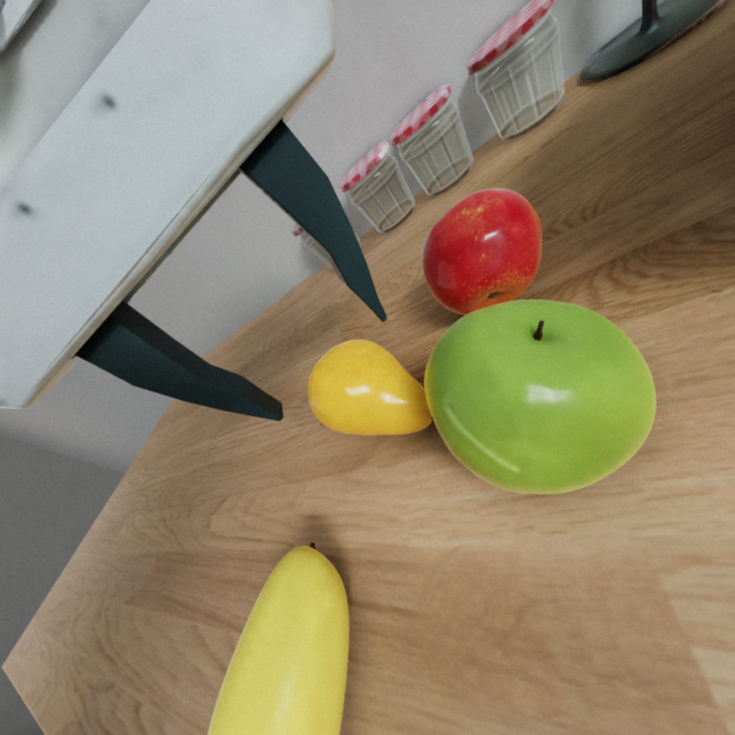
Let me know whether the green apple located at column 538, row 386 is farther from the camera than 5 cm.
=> yes
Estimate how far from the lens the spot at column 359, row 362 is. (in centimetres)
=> 18.1 cm
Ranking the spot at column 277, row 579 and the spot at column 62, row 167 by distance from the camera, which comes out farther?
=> the spot at column 277, row 579
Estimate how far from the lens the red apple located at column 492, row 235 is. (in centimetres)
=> 16.4 cm
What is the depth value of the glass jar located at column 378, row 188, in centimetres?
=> 39.7 cm
